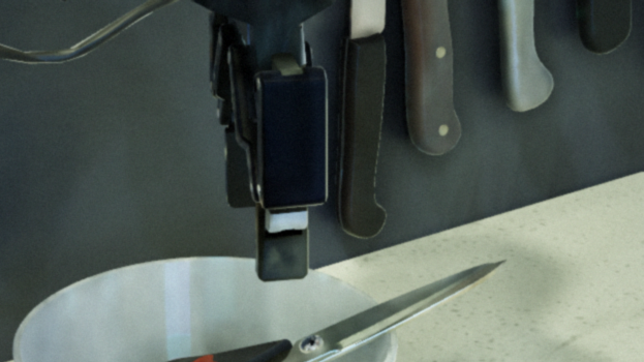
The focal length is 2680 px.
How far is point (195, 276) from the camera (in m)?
1.301
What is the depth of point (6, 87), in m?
1.297
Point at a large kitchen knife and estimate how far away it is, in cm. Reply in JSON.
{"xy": [515, 51], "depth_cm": 145.2}
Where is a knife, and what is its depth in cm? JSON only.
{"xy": [360, 64], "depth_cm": 139.2}
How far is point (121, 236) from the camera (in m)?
1.368
